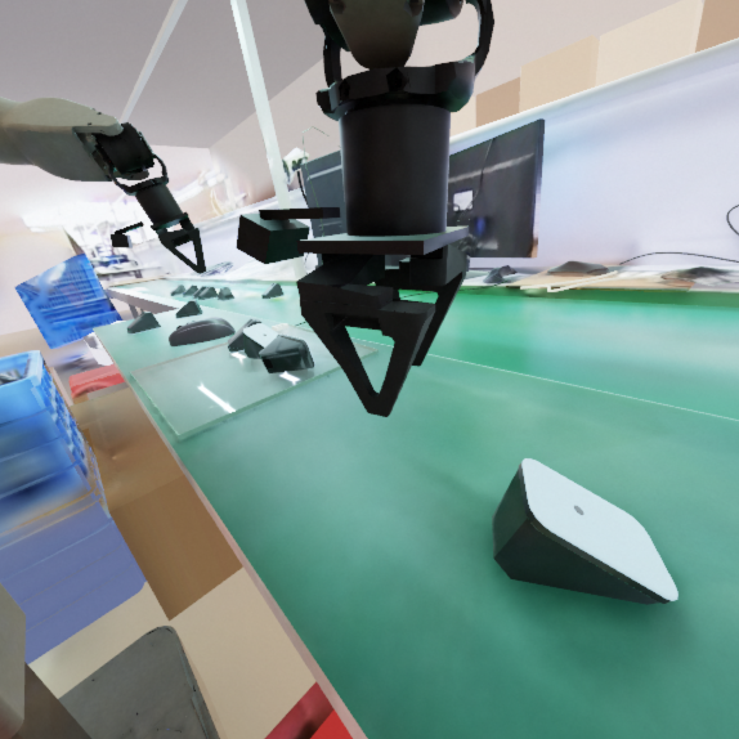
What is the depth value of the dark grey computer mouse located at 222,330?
692 millimeters
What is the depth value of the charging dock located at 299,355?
429 millimeters
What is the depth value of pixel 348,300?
156 millimeters
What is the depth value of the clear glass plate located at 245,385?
425 millimeters
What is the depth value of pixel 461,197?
900 millimeters
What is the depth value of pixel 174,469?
961 millimeters
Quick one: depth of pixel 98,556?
994 millimeters
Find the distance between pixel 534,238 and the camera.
734 millimeters
